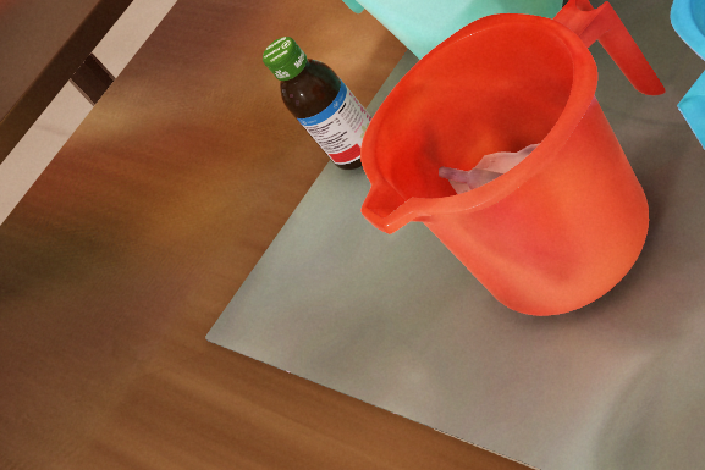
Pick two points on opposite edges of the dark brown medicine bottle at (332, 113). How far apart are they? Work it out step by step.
Physical size ≈ 3.6 cm
Edges: (308, 134), (354, 96)
Size in pixels = √((354 - 308)² + (134 - 96)²) = 60 px
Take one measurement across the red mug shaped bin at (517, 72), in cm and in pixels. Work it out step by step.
Physical size ≈ 14.8 cm
Edges: (460, 261), (613, 9)
Size in pixels = √((613 - 460)² + (261 - 9)²) = 295 px
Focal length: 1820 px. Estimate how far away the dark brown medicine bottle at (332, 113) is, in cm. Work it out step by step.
Distance from the camera = focal length × physical size / size in pixels = 1820 × 3.6 / 60 = 109.2 cm
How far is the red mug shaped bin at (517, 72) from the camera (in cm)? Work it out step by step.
Distance from the camera = focal length × physical size / size in pixels = 1820 × 14.8 / 295 = 91.3 cm
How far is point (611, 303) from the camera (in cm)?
92.8
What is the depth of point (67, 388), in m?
1.12
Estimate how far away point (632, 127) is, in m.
1.00
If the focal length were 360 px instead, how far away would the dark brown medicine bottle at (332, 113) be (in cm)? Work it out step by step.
Distance from the camera = focal length × physical size / size in pixels = 360 × 3.6 / 60 = 21.6 cm
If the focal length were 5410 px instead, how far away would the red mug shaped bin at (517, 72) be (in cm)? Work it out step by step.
Distance from the camera = focal length × physical size / size in pixels = 5410 × 14.8 / 295 = 271.4 cm
